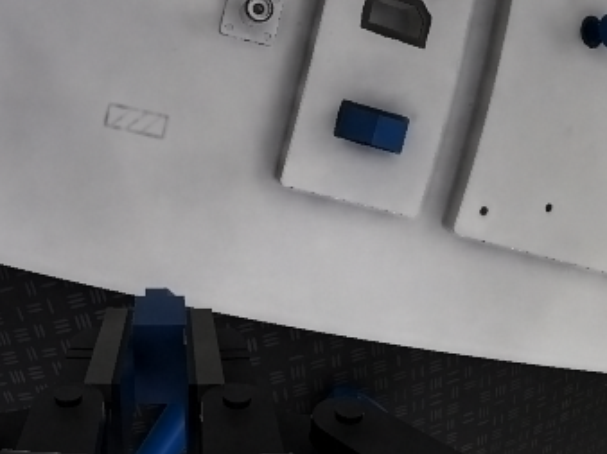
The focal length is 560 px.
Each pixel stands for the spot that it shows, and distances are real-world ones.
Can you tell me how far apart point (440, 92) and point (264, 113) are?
0.059 metres

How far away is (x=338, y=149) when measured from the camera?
17.7 centimetres

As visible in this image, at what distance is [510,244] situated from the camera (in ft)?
0.662

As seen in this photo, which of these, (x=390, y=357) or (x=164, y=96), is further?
(x=390, y=357)

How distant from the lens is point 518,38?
18.1 cm

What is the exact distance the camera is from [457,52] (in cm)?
17.7

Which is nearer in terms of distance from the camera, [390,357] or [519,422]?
[390,357]

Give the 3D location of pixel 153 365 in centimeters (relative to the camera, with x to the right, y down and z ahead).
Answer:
(-3.3, 3.1, 11.9)

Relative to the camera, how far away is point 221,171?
7.05 inches

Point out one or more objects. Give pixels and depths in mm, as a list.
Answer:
- small blue block (383,128): 161 mm

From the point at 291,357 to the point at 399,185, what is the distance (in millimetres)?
78

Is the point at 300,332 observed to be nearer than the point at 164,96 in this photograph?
No

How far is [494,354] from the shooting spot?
226mm

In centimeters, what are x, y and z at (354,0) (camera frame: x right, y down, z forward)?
(1.8, -7.0, 16.5)

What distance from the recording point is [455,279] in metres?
0.210

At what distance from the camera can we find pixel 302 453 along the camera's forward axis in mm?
86

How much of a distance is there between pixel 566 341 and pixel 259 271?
0.148m

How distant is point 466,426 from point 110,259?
0.176 metres
